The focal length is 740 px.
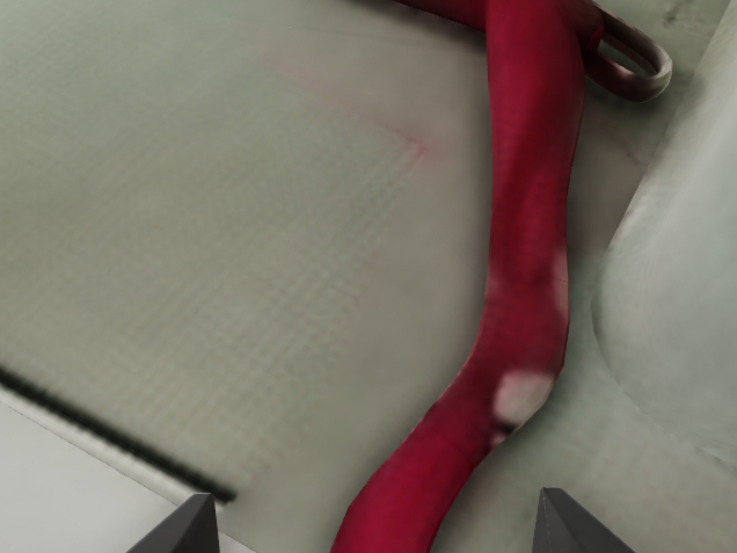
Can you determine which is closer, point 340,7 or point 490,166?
point 490,166

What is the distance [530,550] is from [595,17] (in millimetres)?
112

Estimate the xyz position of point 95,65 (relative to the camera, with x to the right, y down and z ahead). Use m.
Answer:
(-0.063, -0.048, 0.173)

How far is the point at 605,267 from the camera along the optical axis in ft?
0.485

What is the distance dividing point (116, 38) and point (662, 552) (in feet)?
0.522

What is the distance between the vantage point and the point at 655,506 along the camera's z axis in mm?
128

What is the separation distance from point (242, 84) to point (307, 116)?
0.018 metres

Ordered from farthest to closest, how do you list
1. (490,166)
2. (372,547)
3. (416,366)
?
(490,166) → (416,366) → (372,547)

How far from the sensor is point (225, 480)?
5.10 inches

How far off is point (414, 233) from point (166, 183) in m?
0.054

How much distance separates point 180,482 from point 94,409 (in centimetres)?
2.1

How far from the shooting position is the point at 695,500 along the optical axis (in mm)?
128

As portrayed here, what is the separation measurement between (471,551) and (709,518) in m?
0.042

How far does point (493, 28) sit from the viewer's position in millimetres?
162

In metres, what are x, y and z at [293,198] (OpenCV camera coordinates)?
(-0.016, -0.016, 0.157)

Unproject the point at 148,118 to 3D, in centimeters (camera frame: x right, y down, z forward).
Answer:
(-4.9, -3.5, 16.6)

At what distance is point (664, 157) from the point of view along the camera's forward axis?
15.9 cm

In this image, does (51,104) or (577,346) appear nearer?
(577,346)

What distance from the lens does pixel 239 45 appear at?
176 millimetres

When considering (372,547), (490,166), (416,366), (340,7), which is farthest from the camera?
(340,7)

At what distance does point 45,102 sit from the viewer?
0.551 ft

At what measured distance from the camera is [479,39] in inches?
7.01

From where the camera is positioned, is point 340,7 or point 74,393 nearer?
point 74,393
